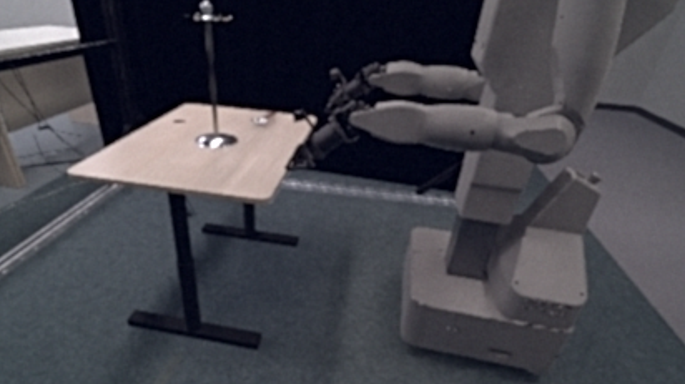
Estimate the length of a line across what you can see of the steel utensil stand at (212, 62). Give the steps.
Physical size ≈ 42.9 cm
Edge pixels: (210, 5), (216, 147)
Size in the image = √((216 - 210)² + (147 - 5)²) = 142 px
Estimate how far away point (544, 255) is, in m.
1.225
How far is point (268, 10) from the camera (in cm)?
224.4
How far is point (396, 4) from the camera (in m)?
2.095
